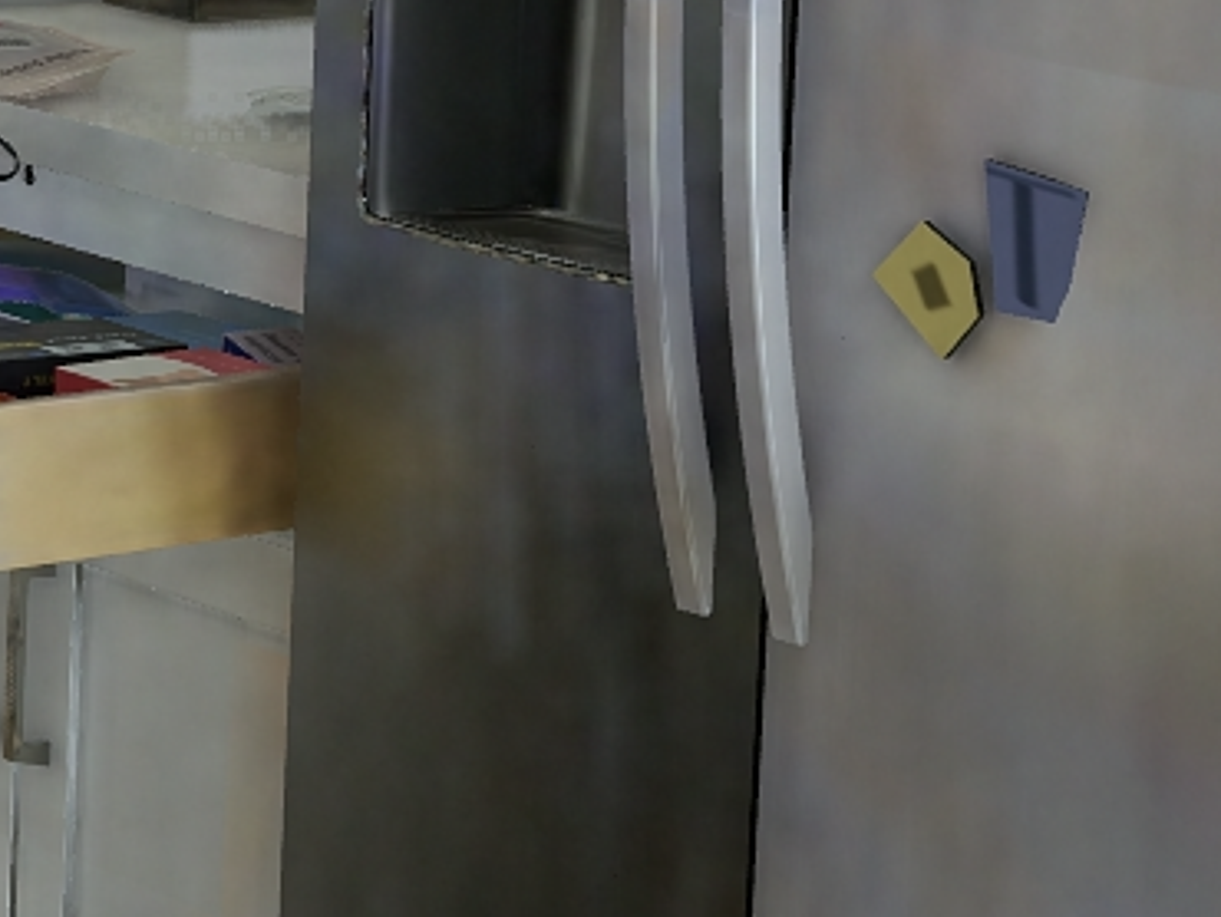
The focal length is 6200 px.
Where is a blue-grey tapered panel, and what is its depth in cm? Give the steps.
Position in the image: (1034, 291)
Endpoints: (1009, 313), (1037, 174)
Size in pixels = √((1037 - 1009)² + (313 - 174)²) = 142 px
True size ≈ 7.7 cm
Depth = focal length · true size / size in pixels = 6200 · 7.7 / 142 = 336.2 cm
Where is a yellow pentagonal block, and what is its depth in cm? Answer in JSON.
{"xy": [942, 291], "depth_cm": 328.9}
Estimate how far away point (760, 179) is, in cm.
336.2
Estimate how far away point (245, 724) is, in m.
4.071
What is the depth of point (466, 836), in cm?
366.9
